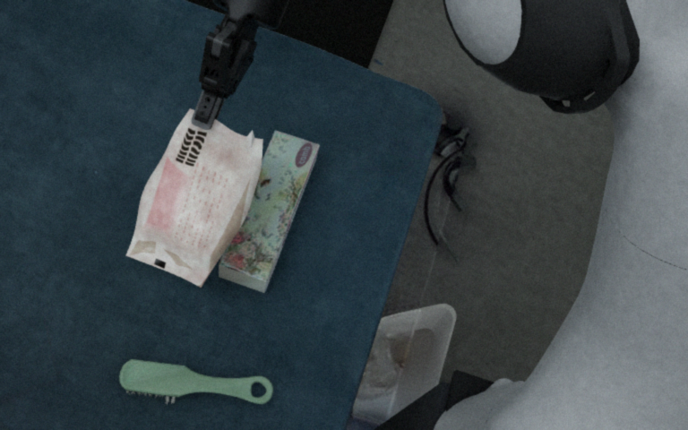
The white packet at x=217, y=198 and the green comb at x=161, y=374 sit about 8.0 in from each other.
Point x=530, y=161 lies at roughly 75.7 in from the camera.
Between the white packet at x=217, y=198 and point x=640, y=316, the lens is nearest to point x=640, y=316.
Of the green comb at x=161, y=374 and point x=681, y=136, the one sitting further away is the green comb at x=161, y=374.
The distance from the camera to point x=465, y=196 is 72.9 in.
